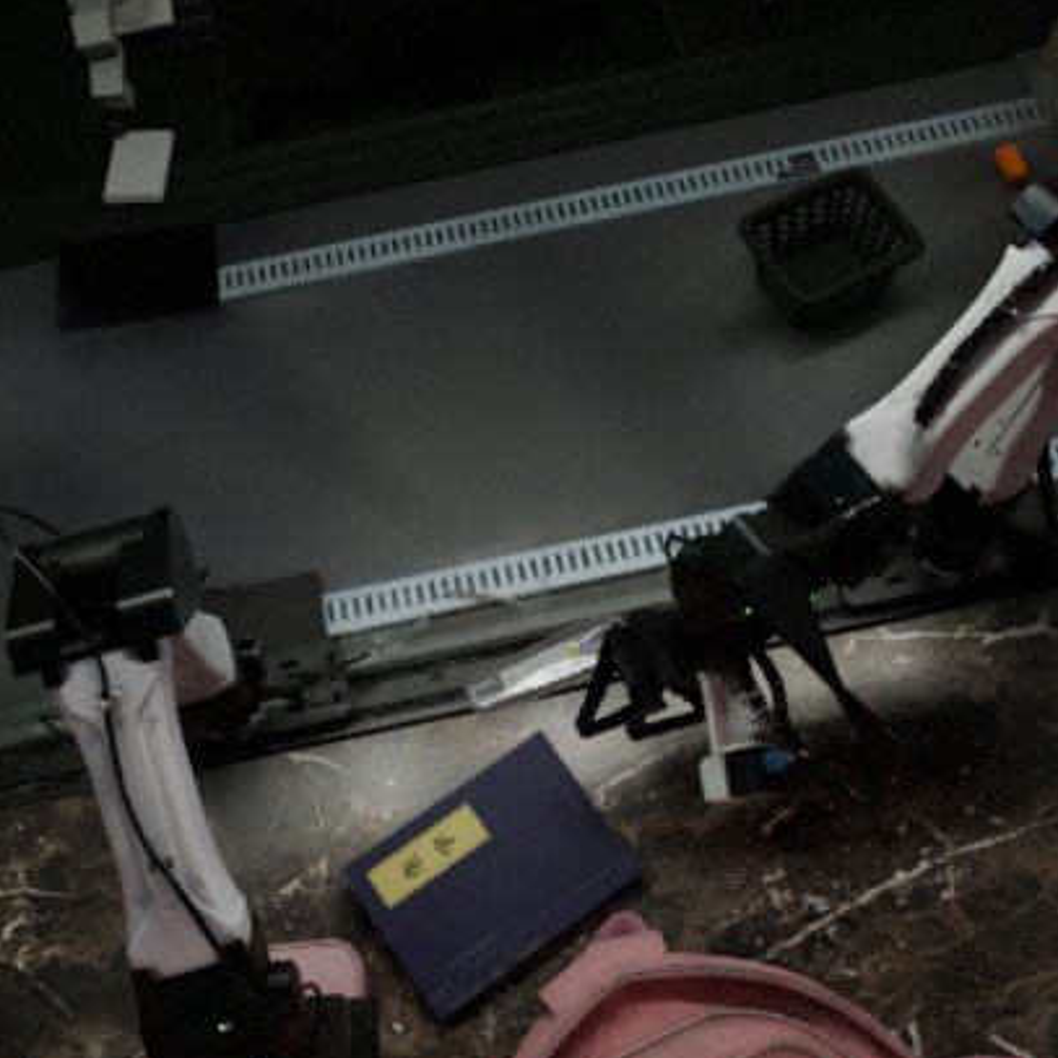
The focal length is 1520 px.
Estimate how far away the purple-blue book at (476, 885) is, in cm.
113.5
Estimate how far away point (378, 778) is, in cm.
121.0
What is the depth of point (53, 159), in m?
2.605
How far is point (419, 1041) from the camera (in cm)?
110.8
